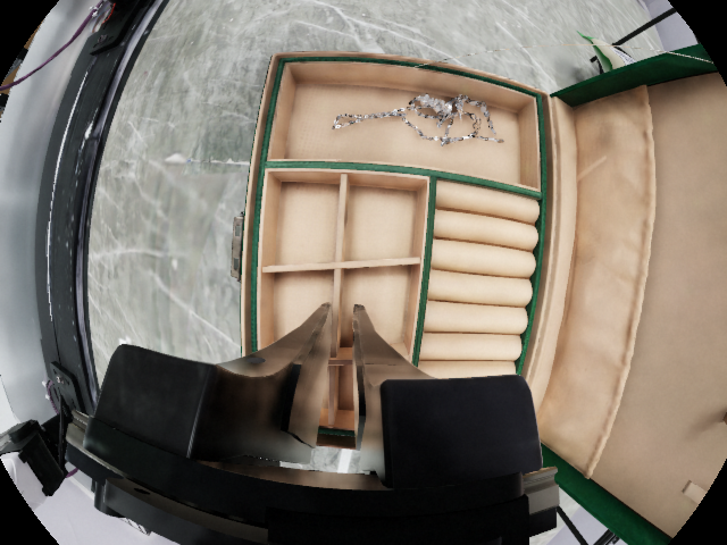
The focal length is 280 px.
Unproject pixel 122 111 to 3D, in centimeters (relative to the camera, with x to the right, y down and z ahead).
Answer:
(-24.7, -16.4, 17.8)

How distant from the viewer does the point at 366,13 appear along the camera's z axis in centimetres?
17.1

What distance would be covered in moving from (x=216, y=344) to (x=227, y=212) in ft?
0.35

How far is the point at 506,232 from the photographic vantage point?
134 millimetres

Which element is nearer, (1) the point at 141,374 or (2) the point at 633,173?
(1) the point at 141,374

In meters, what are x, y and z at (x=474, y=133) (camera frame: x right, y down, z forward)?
(0.066, -0.083, 0.144)

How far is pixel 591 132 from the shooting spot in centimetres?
11.2

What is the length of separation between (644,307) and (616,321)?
1.8 centimetres

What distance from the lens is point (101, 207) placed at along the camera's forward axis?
7.46 inches

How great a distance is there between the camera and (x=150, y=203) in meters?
0.19

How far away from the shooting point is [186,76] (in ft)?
0.58

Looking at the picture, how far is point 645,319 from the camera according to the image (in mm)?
87

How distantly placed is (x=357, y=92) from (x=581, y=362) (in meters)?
0.20

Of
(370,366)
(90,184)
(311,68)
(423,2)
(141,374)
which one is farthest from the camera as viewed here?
(90,184)

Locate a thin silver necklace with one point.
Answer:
[439,105]

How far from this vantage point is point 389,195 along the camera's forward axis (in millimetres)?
152

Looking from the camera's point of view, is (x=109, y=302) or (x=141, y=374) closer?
(x=141, y=374)

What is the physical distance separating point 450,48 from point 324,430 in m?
0.30
